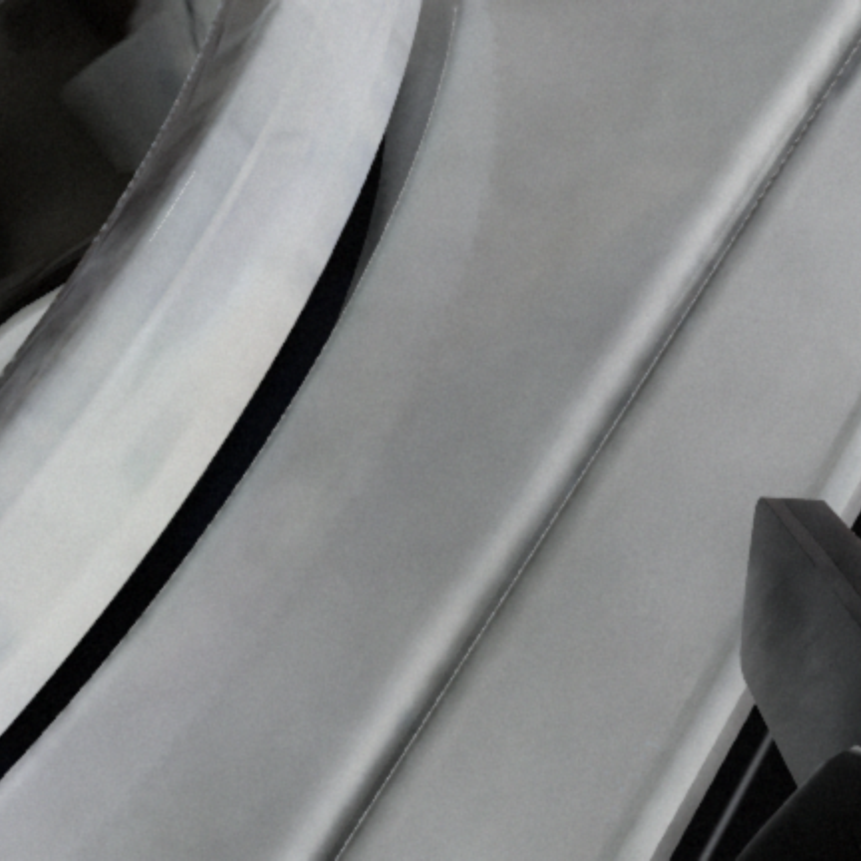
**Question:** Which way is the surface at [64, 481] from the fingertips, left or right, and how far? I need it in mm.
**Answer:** Centering the tool tip on the surface at [64, 481] calls for a sideways translation of 61 mm left.

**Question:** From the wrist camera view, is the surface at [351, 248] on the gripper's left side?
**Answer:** yes

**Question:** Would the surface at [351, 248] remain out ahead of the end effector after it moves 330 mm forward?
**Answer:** no

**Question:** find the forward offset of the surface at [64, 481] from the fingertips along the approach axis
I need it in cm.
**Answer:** For the fingertips to be even with the surface at [64, 481], the arm must advance 7.0 cm.

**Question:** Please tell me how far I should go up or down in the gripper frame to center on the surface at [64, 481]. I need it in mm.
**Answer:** For the arm to point straight at the surface at [64, 481], its up/down shift in the tool frame is 19 mm down.

